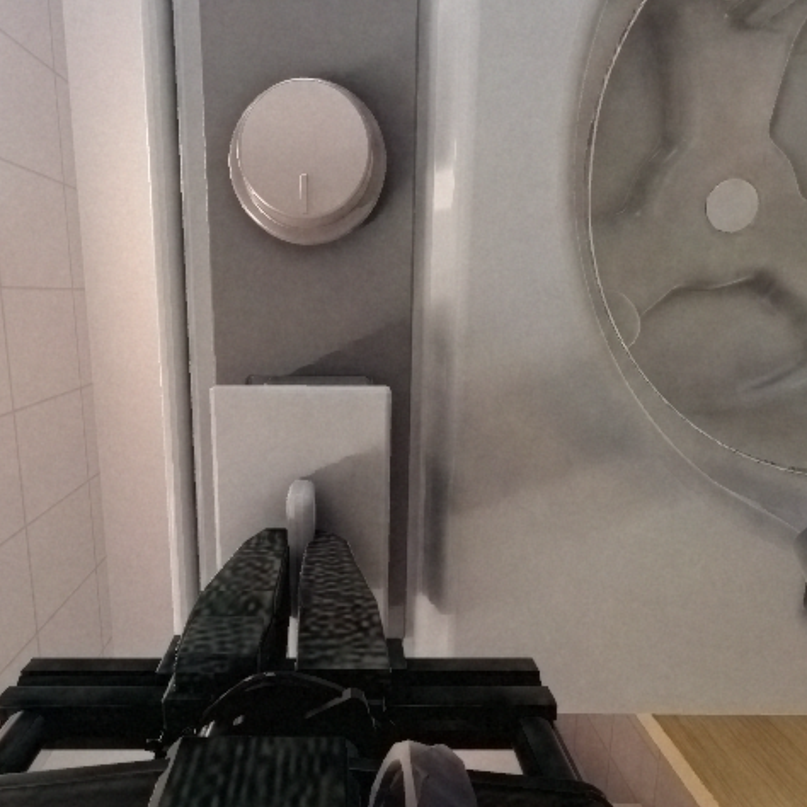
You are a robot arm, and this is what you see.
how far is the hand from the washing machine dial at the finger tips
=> 11.3 cm away.
